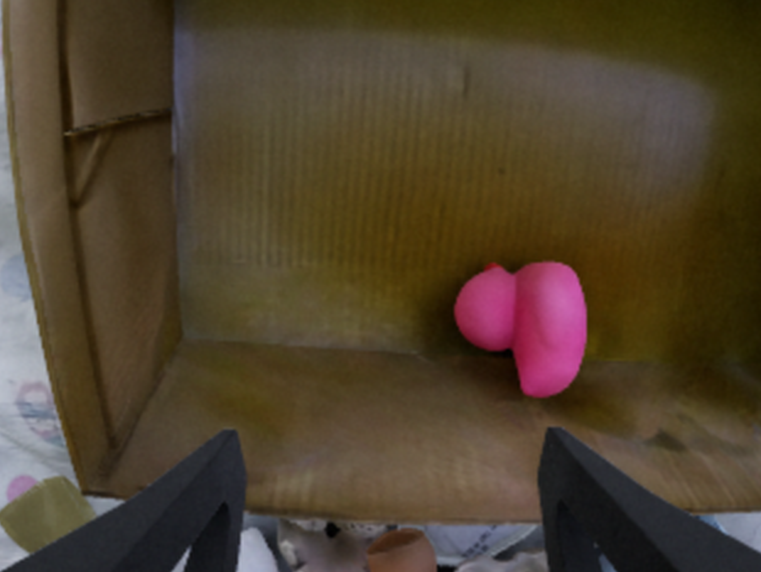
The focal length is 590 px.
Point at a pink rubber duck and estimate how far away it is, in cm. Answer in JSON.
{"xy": [484, 310], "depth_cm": 19.8}
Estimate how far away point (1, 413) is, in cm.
22.3
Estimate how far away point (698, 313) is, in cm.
22.9
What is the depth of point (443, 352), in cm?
23.5
